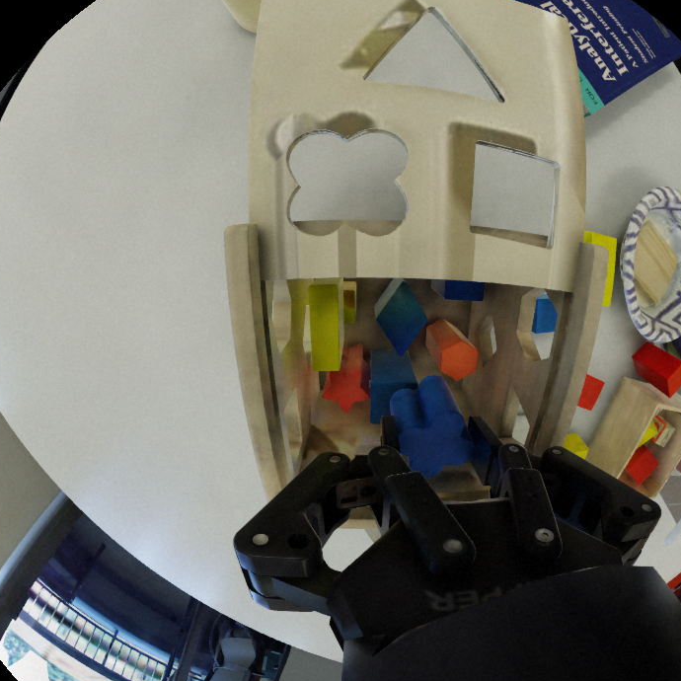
which one closer to gripper, the red hexagon block at (460, 365) or the patterned dish at (675, 210)?
1) the patterned dish 2) the red hexagon block
2
